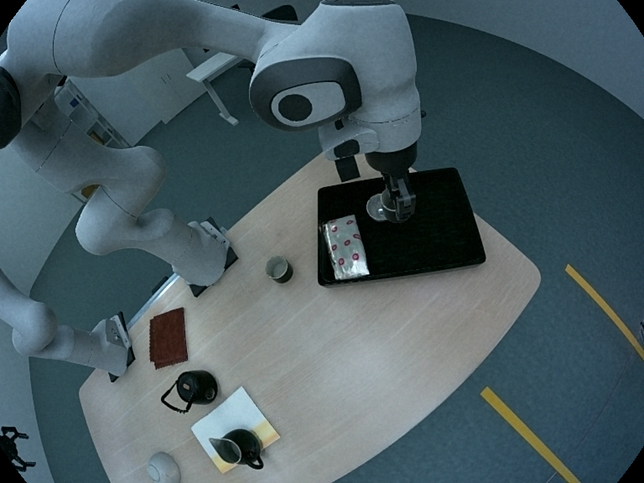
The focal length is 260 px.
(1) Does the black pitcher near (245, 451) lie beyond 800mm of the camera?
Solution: No
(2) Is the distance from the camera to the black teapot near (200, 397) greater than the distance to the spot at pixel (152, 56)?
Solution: Yes
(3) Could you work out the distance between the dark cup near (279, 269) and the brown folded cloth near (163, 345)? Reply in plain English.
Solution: About 425mm, straight-line.
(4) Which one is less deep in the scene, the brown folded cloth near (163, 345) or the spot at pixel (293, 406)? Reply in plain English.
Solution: The closer one is the spot at pixel (293, 406).
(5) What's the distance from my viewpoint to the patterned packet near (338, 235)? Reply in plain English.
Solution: Around 592mm.
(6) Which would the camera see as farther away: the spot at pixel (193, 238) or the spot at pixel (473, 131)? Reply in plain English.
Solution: The spot at pixel (473, 131), it's more distant.
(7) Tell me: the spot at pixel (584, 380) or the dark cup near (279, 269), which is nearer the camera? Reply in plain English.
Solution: The dark cup near (279, 269), it seems.
